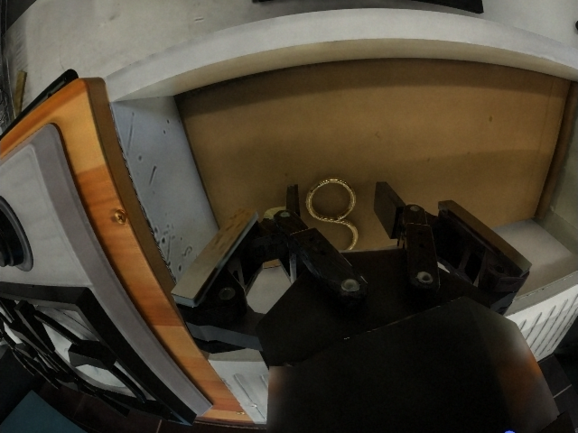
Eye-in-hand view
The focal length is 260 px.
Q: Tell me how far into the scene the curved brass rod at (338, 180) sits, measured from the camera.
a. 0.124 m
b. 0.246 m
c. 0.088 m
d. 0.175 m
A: d. 0.175 m
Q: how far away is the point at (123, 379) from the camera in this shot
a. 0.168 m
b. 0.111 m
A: b. 0.111 m
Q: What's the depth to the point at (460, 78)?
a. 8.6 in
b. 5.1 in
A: b. 5.1 in
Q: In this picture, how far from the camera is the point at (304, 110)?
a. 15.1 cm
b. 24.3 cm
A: a. 15.1 cm
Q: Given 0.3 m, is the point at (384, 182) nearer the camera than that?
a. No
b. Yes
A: b. Yes
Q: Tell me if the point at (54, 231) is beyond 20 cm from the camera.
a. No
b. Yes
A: a. No
